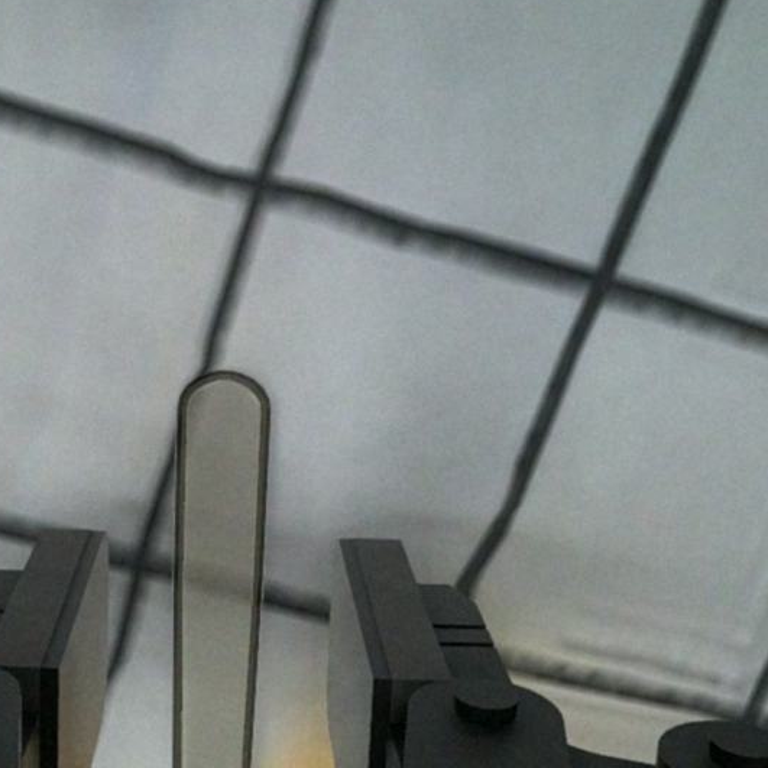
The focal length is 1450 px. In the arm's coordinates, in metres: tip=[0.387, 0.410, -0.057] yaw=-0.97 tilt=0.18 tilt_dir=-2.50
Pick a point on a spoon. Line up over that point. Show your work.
Spoon: pixel (204, 718)
Spot straight below the gripper: (219, 565)
Offset right in the picture ≈ -0.001 m
Offset up in the picture ≈ -0.020 m
Picture right, in the arm's axes = (cos(yaw), sin(yaw)) = (cos(-0.97), sin(-0.97)) = (0.565, -0.825)
Picture up, in the arm's axes = (-sin(yaw), cos(yaw)) = (0.825, 0.565)
Move = offset right × picture right + offset up × picture up = -0.001 × (0.565, -0.825) + (-0.020) × (0.825, 0.565) = (-0.017, -0.010) m
Target = tip + move = (0.387, 0.410) + (-0.017, -0.010) = (0.370, 0.400) m
Length of the move = √((-0.017)² + (-0.010)²) = 0.01972 m
Lined up to begin with (within 0.02 m)? 0.01972 < 0.02, so yes
